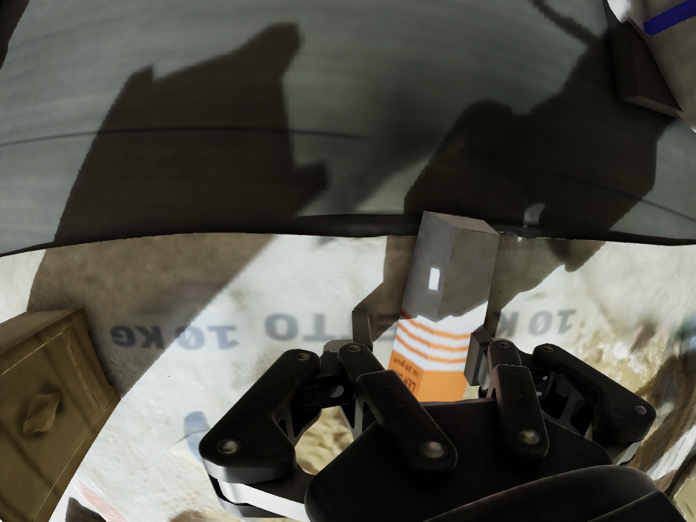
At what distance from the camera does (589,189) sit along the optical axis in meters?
0.161

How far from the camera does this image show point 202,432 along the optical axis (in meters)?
0.187

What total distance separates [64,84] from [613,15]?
0.340m

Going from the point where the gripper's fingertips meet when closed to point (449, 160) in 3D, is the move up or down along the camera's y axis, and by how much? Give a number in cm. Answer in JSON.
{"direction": "up", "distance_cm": 8.4}

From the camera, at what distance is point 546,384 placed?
11.2 cm

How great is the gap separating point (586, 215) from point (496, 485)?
0.555 ft

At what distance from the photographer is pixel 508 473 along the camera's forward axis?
0.209 ft

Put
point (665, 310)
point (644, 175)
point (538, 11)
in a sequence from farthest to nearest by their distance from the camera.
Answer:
1. point (665, 310)
2. point (644, 175)
3. point (538, 11)

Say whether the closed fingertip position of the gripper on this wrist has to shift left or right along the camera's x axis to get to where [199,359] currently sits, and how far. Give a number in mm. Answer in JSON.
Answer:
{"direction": "left", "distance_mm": 115}

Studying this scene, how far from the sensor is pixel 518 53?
0.142 m

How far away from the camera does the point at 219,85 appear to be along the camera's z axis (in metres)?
0.146

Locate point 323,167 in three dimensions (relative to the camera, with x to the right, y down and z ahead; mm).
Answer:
(-12, -45, 159)

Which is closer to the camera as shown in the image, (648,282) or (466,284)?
(466,284)

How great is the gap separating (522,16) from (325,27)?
11.0 cm

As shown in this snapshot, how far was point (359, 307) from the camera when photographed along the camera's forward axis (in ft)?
0.542

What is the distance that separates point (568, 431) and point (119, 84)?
251 millimetres

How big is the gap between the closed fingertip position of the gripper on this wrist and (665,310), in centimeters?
21.5

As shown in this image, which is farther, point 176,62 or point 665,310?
point 665,310

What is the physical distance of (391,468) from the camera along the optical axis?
0.069 meters

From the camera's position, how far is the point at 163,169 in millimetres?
155

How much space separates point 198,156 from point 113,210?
0.063 meters

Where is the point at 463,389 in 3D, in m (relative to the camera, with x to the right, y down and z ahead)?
(0.055, 0.062, 0.148)

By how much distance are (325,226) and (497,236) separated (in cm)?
8.2

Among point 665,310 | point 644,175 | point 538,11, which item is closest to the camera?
point 538,11

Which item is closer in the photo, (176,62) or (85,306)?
(176,62)

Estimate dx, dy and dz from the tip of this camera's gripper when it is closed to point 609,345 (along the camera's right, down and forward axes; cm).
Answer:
(15.2, 2.6, 1.3)

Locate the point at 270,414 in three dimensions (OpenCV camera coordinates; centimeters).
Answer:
(-2.1, 4.3, 8.5)
